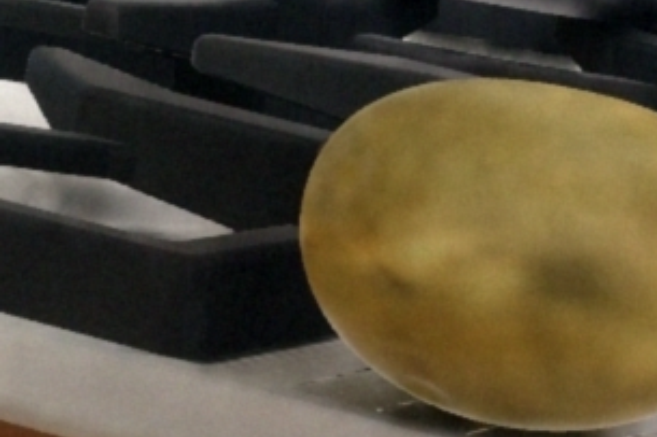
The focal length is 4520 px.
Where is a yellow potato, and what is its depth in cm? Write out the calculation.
Pixel: (451, 285)
Opposite edges: (510, 425), (577, 90)
Size in the image = sqrt((577 - 510)^2 + (425 - 90)^2) = 342 px
Physical size: about 3.2 cm
Distance = focal length * physical size / size in the image = 4520 * 3.2 / 342 = 42.3 cm
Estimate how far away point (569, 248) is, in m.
0.41
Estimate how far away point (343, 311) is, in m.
0.42
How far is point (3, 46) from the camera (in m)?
0.59
